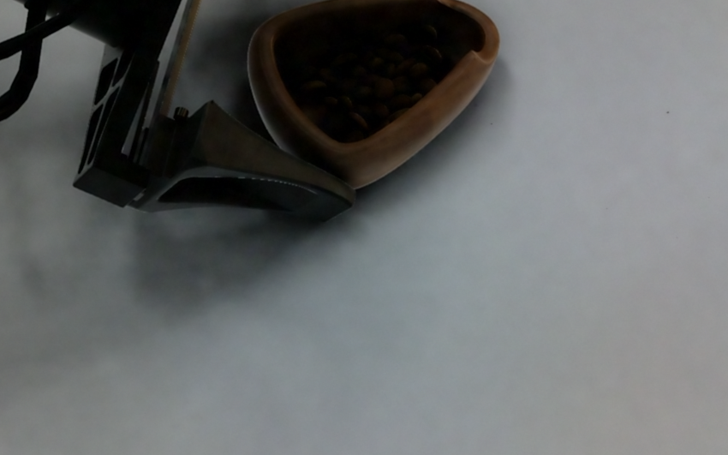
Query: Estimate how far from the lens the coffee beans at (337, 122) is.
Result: Roughly 0.516 m.
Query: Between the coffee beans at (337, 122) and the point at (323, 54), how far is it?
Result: Roughly 0.034 m.
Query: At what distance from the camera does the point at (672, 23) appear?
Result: Roughly 0.551 m.
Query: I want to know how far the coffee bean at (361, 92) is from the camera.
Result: Roughly 0.522 m.
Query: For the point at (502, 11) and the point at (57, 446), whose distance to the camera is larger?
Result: The point at (502, 11).
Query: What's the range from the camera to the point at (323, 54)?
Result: Roughly 0.536 m.
